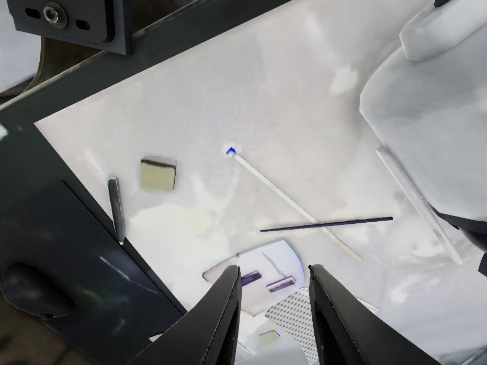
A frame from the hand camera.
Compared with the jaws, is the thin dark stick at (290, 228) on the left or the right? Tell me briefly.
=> Right for the thin dark stick at (290, 228).
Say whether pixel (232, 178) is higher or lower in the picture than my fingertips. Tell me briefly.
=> In the picture, pixel (232, 178) appears higher than the fingertips.
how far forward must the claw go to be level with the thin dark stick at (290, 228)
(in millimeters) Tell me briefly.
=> I'd say 161mm.
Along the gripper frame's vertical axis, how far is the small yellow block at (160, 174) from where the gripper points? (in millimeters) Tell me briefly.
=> Go 15mm down.
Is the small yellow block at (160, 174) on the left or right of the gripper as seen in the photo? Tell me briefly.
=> Left, I think.
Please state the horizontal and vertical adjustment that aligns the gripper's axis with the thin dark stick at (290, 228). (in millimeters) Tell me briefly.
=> Go 23mm to the right and 81mm down.
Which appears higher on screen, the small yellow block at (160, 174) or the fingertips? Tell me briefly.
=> In the picture, the small yellow block at (160, 174) appears higher than the fingertips.
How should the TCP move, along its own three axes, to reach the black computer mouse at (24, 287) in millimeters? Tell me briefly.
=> It needs 312mm to the left, 170mm down and 160mm forward.
